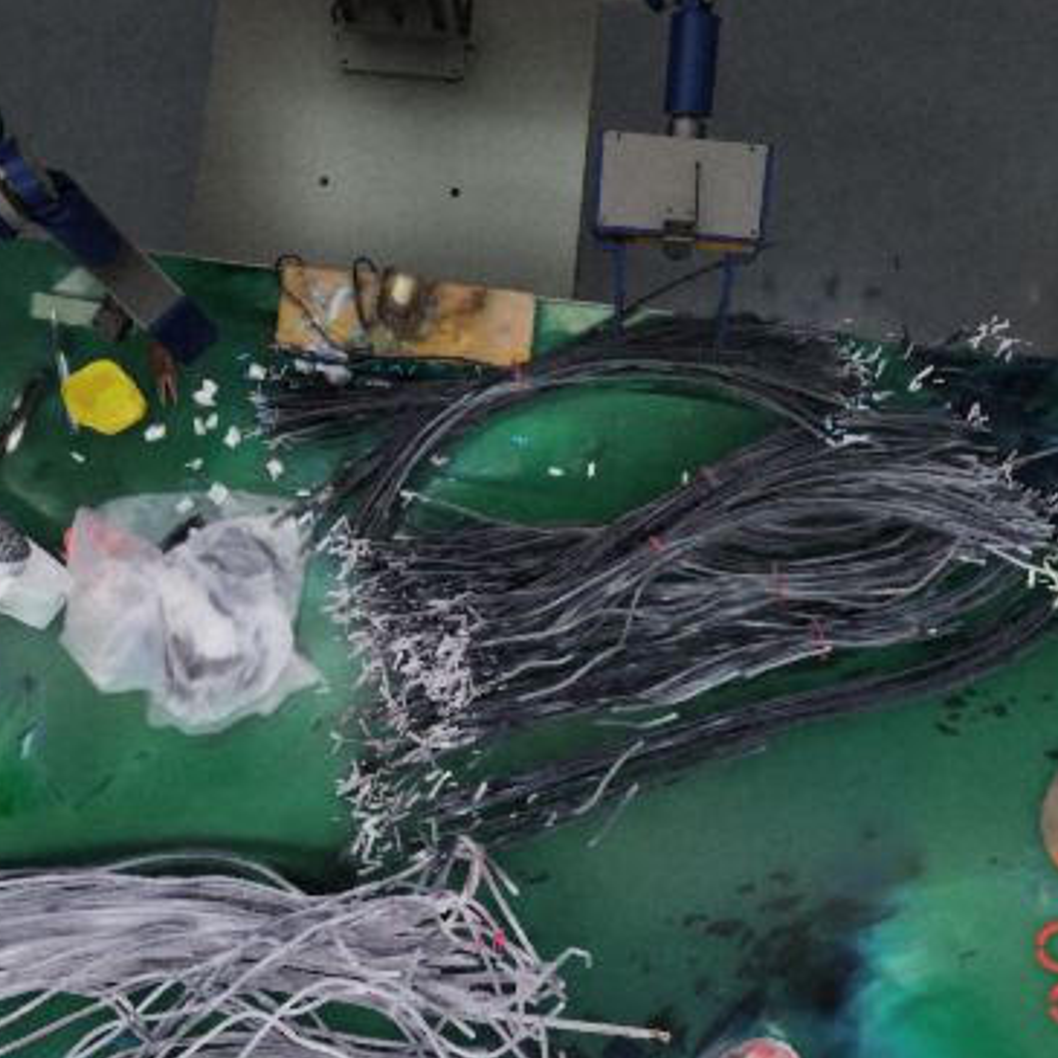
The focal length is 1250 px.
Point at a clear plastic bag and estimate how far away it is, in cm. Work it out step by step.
Location: (201, 595)
Edges: (189, 492), (189, 735)
Size in pixels = 735 - 492 = 243 px
Actual size: about 24.2 cm
Depth = focal length * actual size / size in pixels = 1250 * 24.2 / 243 = 124.5 cm
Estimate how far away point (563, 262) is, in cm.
167.6
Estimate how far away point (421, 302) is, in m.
1.253
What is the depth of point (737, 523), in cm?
113.6
